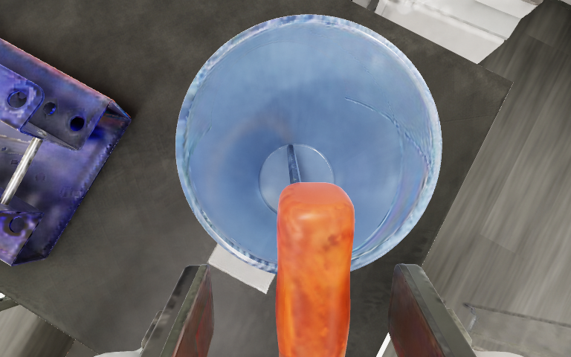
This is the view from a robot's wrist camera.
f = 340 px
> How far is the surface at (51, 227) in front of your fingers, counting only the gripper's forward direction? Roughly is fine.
About 6 inches.
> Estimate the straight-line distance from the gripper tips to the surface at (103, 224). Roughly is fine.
About 8 inches.
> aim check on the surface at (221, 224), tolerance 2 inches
Yes.
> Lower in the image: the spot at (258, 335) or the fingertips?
The spot at (258, 335) is lower in the image.
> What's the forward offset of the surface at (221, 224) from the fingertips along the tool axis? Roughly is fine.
About 1 inch.
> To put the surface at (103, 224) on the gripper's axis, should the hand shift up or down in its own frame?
In the gripper frame, the vertical direction toward the surface at (103, 224) is down.
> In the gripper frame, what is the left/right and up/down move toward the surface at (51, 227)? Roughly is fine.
It's 7 inches to the left and 2 inches down.
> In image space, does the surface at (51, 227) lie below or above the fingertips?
In the frame, the surface at (51, 227) is above the fingertips.
